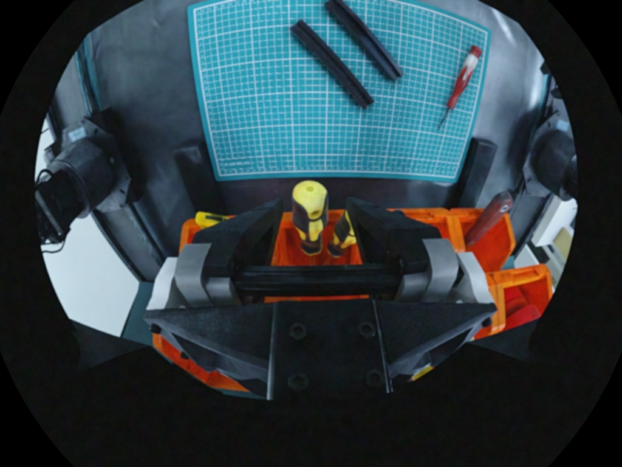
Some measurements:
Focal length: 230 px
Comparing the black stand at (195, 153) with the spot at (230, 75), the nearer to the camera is the spot at (230, 75).
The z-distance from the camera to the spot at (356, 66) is 0.251 meters.
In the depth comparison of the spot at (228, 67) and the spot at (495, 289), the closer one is the spot at (495, 289).
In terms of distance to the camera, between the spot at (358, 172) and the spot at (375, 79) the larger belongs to the spot at (358, 172).
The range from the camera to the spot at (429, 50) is 0.221 meters.
